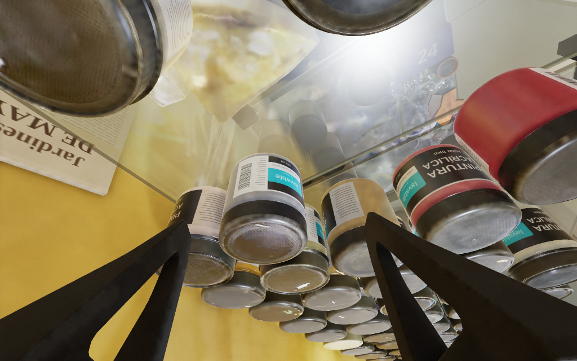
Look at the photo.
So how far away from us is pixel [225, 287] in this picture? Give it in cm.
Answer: 22.7 cm
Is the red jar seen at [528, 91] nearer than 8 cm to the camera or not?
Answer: No
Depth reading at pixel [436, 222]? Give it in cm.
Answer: 17.0 cm
